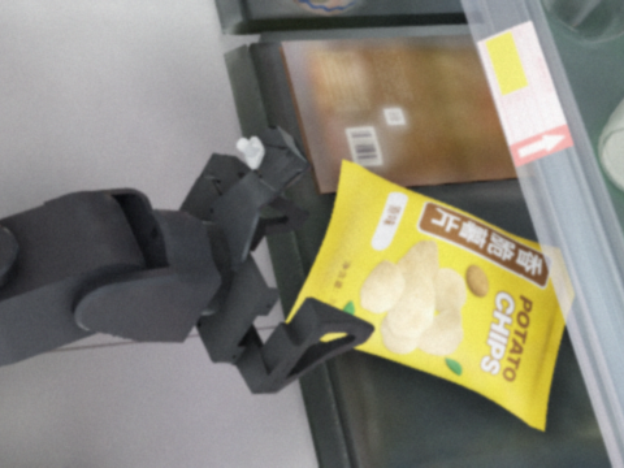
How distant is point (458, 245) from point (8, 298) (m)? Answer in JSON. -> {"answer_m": 0.477}
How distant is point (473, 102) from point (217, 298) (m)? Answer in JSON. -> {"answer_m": 0.514}
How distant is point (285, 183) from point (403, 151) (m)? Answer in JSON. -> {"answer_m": 0.429}
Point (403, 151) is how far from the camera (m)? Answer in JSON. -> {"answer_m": 1.111}
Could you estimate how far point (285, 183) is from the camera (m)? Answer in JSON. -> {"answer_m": 0.696}
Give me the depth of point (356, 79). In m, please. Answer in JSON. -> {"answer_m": 1.135}
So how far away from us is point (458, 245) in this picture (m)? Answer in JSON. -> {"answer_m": 1.026}
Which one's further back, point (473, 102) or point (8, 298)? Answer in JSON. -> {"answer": "point (473, 102)"}
